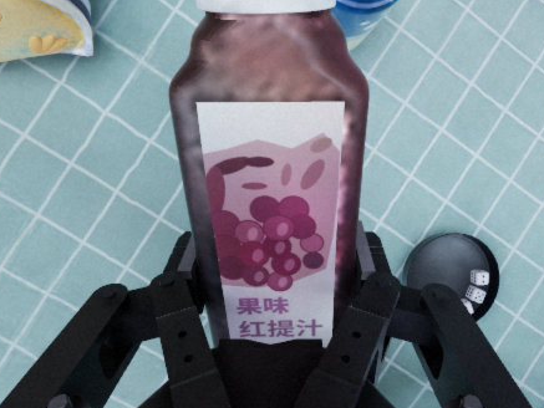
In this picture, how far from the camera is the dark reddish-brown juice bottle at pixel (262, 152) (inches)? Answer in JSON.
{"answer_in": 4.9}
Length of the straight line joining the spot at (381, 250) and the spot at (438, 289) (inches)? Answer in JSON.
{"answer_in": 1.3}
the camera and the spot at (67, 281) less than 20 inches apart? Answer in JSON.
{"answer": true}
Find the depth of the spot at (113, 321). I need it in inches. Answer in JSON.
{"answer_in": 5.3}
I need the actual distance from the spot at (67, 281) to the dark reddish-brown juice bottle at pixel (262, 152), not the on-screen one. I need it in inches. Answer in JSON.
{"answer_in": 10.5}
What's the extra depth of the spot at (486, 218) beyond the spot at (381, 250) (inches)? Answer in JSON.
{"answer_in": 7.1}
From where this photo was taken, how far away is the spot at (438, 289) (inches)? Answer in JSON.
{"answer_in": 5.3}
What's the as-the-crow-flies distance from the spot at (486, 218) to the spot at (66, 215) (inches)? Answer in JSON.
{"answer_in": 13.6}
